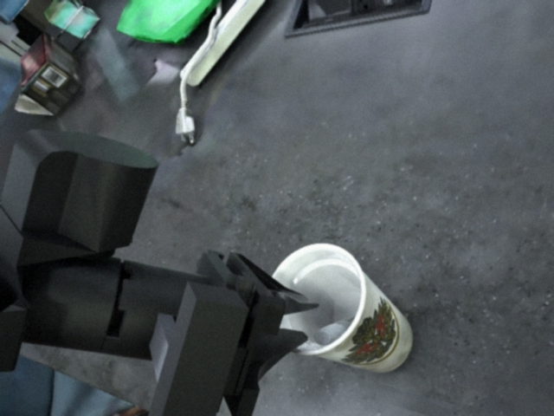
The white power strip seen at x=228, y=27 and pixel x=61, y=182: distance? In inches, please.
25.5 inches
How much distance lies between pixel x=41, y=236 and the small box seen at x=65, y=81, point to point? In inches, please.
35.8 inches
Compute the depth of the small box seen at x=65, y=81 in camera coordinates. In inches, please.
42.5 inches
